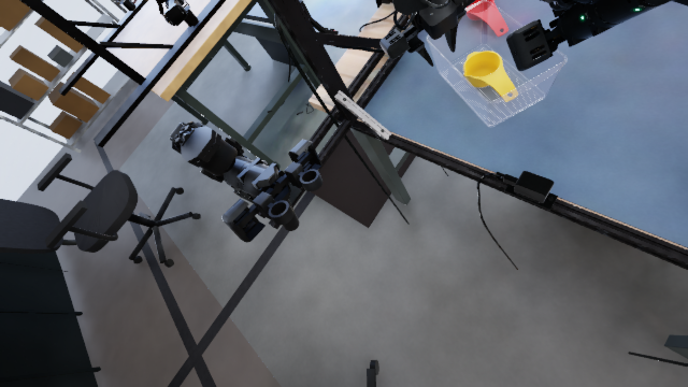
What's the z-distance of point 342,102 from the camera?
0.63 m
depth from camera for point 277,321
1.52 m
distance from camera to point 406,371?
1.20 m
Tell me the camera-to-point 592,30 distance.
0.37 m
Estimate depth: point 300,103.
2.15 m
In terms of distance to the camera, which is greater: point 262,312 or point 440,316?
point 262,312
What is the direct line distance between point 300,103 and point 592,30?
1.95 m
